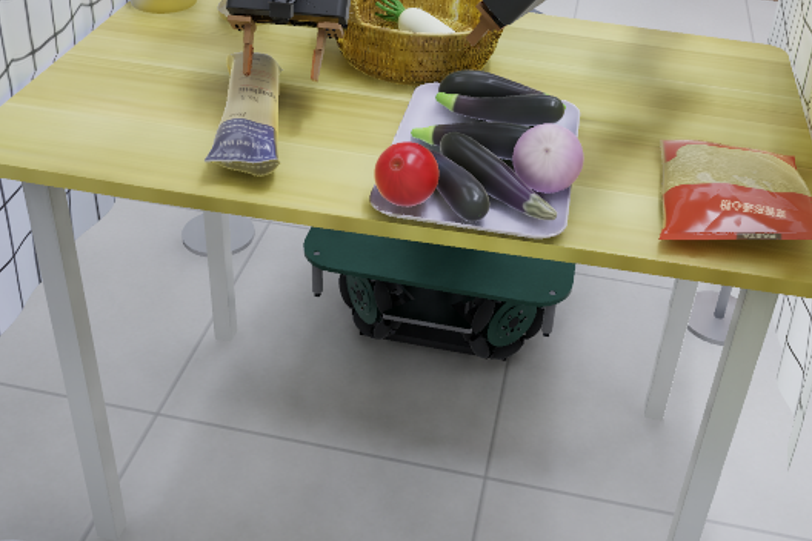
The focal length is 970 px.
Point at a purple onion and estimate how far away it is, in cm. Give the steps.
Pixel: (543, 171)
Edge pixels: (524, 133), (573, 182)
Span in pixels = √((573 - 524)² + (182 - 133)²) = 69 px
Actual span ≈ 7.8 cm
Depth = focal length × actual span / span in pixels = 970 × 7.8 / 69 = 109.7 cm
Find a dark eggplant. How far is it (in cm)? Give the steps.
Pixel: (462, 105)
Edge pixels: (447, 108), (564, 110)
Span in pixels = √((564 - 447)² + (110 - 108)²) = 117 px
Actual span ≈ 14.5 cm
Depth = focal length × actual span / span in pixels = 970 × 14.5 / 117 = 120.2 cm
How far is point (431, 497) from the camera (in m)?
1.638
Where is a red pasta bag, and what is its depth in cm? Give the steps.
Pixel: (728, 191)
Edge pixels: (661, 189), (808, 189)
Span in pixels = 808 - 661 = 147 px
Actual span ≈ 16.2 cm
Depth = focal length × actual span / span in pixels = 970 × 16.2 / 147 = 106.9 cm
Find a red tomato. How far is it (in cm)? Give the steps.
Pixel: (402, 172)
Edge pixels: (374, 173), (438, 173)
Span in pixels = 438 - 374 = 64 px
Actual span ≈ 6.8 cm
Depth = focal length × actual span / span in pixels = 970 × 6.8 / 64 = 103.1 cm
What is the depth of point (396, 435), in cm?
174.4
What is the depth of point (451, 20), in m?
1.451
